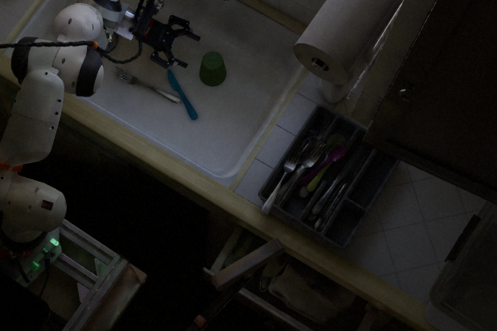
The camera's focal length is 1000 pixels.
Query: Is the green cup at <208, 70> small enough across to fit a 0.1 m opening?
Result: yes
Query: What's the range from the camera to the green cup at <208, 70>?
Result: Roughly 2.80 m.
